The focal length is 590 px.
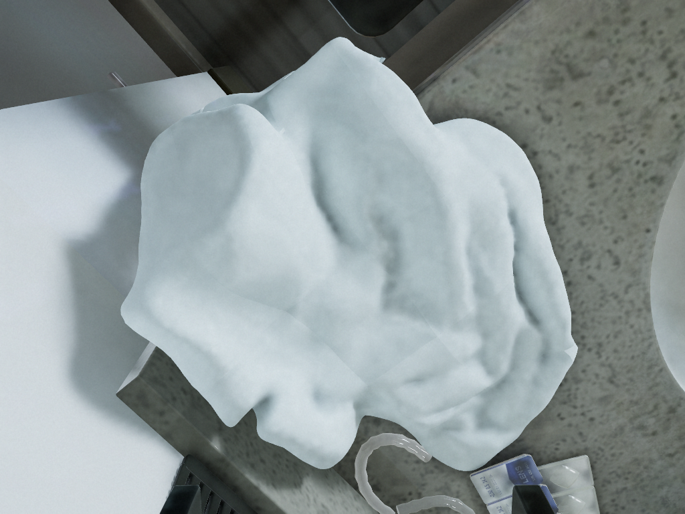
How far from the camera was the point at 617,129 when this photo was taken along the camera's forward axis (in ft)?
1.160

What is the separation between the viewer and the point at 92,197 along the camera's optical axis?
439mm

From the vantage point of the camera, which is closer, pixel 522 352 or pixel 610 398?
pixel 522 352

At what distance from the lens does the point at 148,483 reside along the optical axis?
0.300 metres

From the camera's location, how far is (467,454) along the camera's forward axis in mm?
403

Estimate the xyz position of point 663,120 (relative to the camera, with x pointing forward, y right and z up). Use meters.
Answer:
(0.352, 0.190, 0.081)

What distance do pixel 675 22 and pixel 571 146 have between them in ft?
0.280

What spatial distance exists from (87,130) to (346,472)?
0.351 m

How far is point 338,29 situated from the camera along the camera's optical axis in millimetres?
1189

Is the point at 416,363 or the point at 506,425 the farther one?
the point at 506,425

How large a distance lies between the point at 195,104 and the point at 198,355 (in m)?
0.636

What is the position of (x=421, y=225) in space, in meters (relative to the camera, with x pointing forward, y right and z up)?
(0.316, 0.042, 0.017)

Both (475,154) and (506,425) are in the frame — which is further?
(506,425)

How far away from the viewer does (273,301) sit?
12.09 inches

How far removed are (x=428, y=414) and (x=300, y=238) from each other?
0.490ft

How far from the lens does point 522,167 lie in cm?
33.1

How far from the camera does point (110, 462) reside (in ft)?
0.948
